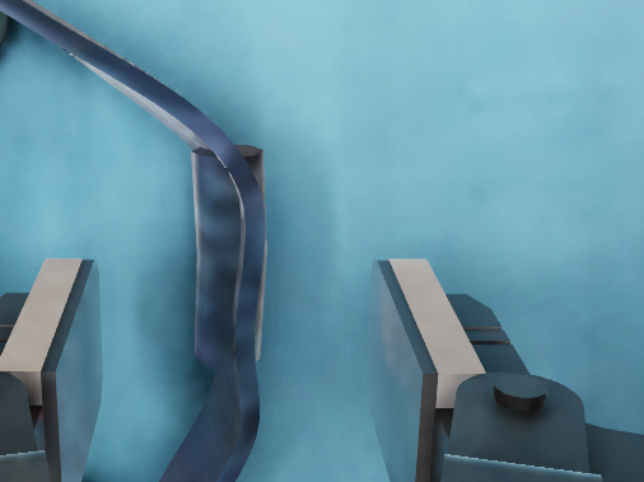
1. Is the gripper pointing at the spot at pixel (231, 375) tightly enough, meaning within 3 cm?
yes
